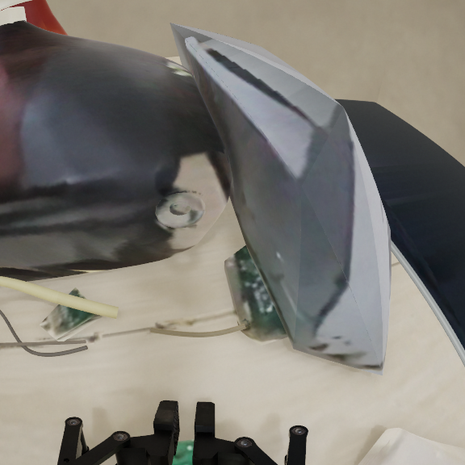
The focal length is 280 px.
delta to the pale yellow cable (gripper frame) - 3.2 in left / 1.9 in up / 1.2 in forward
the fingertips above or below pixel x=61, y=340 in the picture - Below
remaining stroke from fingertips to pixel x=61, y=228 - 0.8 in
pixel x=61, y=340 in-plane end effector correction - 3.0 in left / 0.8 in up
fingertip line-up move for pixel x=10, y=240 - 3.8 in left / 3.1 in up
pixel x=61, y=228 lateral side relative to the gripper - Left
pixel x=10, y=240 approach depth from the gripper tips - 0.6 in
